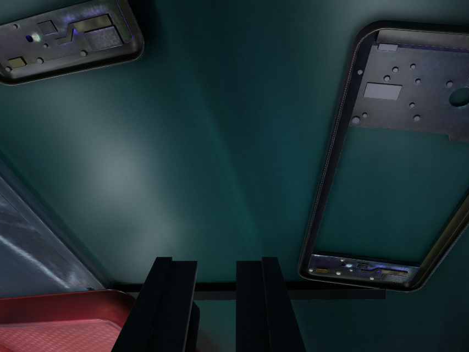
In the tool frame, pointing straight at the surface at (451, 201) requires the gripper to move down.
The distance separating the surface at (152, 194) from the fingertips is 12.1 centimetres.
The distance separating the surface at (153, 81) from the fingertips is 10.0 centimetres.
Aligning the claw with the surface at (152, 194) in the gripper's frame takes 4.5 centimetres to the left and 2.0 centimetres down.
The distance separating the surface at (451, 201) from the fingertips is 14.5 centimetres.
